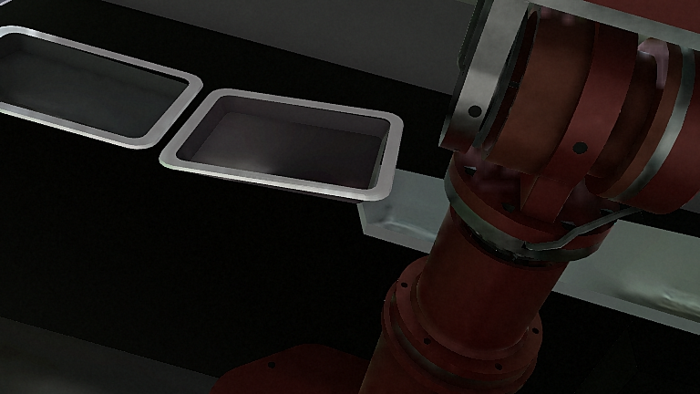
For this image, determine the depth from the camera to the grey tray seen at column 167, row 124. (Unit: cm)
81.4 centimeters

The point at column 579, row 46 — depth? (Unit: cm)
33.0 centimeters

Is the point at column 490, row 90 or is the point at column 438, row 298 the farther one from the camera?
The point at column 438, row 298

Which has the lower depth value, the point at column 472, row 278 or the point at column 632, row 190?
The point at column 632, row 190

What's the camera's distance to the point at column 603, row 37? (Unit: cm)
32.7 centimeters

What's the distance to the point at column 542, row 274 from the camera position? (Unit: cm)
41.3 centimeters

